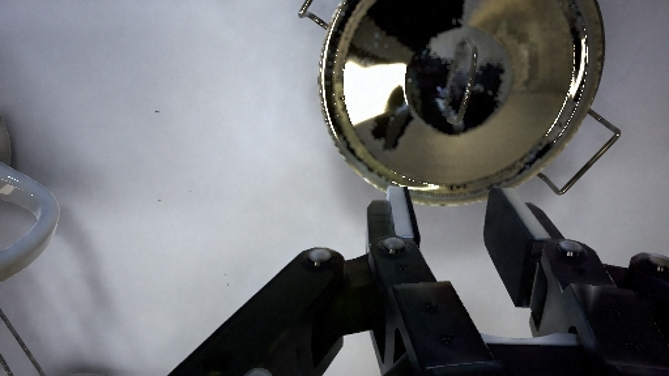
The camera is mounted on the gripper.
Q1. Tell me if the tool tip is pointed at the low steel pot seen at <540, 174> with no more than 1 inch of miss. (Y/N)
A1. N

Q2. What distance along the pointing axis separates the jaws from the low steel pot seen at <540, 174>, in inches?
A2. Approximately 1.6 inches.

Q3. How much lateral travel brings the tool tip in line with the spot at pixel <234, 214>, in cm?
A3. It's 8.9 centimetres to the left.

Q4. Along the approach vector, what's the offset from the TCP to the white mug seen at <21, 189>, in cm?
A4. Still 5.0 centimetres.

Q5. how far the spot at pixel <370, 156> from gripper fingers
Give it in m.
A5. Around 0.040 metres, I'd say.

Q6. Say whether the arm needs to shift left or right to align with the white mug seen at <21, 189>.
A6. Left for the white mug seen at <21, 189>.

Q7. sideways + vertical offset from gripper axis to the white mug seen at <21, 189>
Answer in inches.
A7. The gripper should go 7.1 inches to the left and 0.6 inches down.

